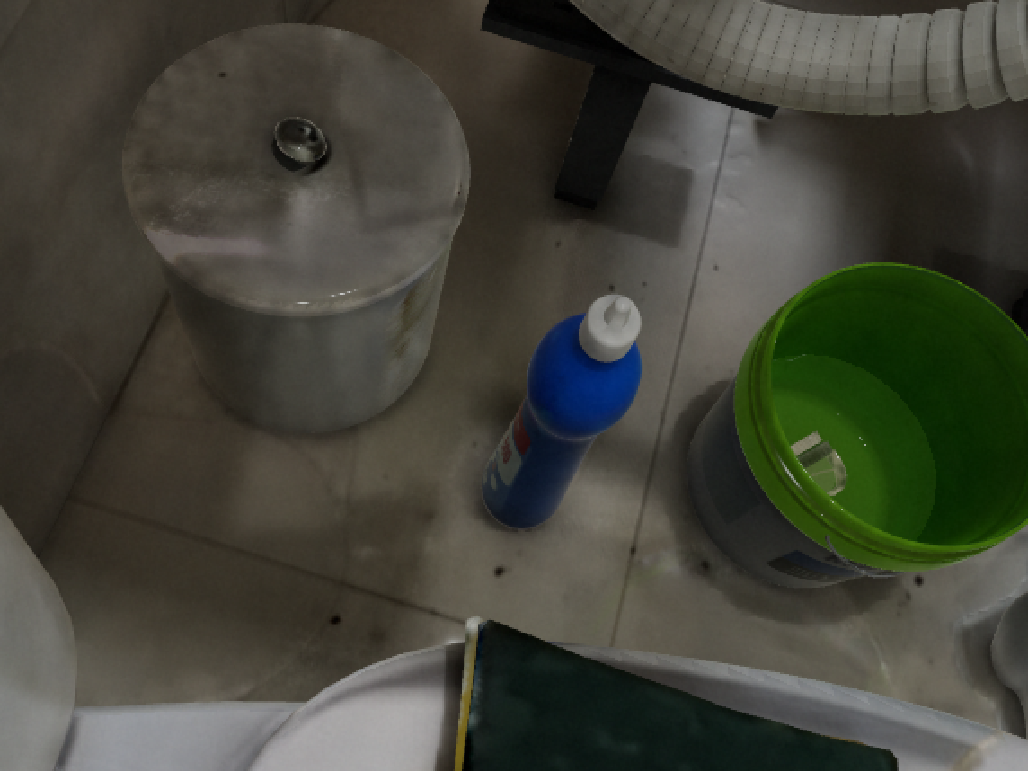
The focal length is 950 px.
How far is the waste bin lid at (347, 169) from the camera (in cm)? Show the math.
Physical size ~ 20.4 cm
Endpoints: (122, 169), (470, 169)
Size in pixels = 470 - 122 = 348 px
Distance = focal length * physical size / size in pixels = 950 * 20.4 / 348 = 55.7 cm
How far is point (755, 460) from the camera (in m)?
0.595
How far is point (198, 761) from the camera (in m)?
0.267
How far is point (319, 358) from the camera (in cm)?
60.1
